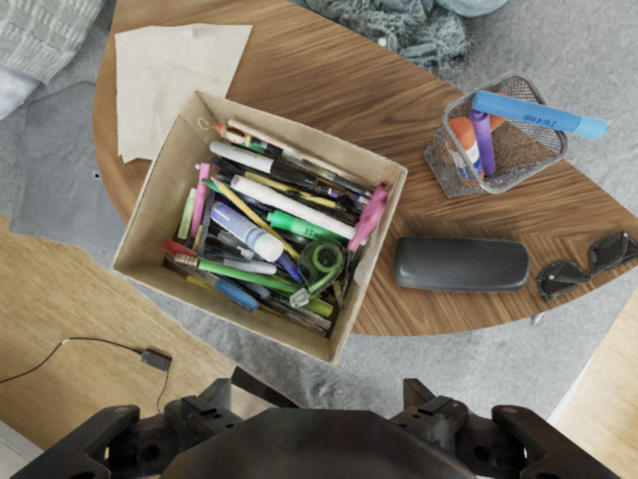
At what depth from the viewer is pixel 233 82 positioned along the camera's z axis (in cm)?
43.8

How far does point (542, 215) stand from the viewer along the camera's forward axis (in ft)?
1.388

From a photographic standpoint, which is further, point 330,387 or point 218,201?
point 330,387

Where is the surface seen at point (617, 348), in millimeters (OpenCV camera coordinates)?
(1161, 421, 1298)

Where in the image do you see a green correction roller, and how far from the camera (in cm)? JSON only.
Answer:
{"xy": [326, 264], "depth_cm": 35.7}

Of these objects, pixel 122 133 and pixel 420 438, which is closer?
pixel 420 438

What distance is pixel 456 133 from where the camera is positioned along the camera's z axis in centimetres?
33.3

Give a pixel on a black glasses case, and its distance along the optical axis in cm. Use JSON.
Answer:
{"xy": [451, 266], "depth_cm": 38.4}

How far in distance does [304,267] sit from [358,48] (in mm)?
303

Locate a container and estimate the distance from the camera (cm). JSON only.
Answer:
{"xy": [491, 182], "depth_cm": 37.5}

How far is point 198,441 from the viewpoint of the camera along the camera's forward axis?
101 mm

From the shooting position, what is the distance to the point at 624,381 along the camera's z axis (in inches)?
50.93

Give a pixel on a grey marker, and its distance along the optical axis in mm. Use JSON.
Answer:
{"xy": [233, 263], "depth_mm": 348}

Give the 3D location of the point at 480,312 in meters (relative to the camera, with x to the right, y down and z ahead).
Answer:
(0.200, 0.090, 0.414)

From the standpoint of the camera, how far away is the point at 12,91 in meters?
0.803

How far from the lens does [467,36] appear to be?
2.767 feet

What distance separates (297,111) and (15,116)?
948mm

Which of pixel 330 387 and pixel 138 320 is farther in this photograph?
pixel 138 320

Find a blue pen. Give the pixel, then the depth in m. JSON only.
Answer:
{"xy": [549, 116], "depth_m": 0.305}

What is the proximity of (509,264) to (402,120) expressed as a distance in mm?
220

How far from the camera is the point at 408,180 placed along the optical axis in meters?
0.427

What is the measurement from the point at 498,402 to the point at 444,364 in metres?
0.166
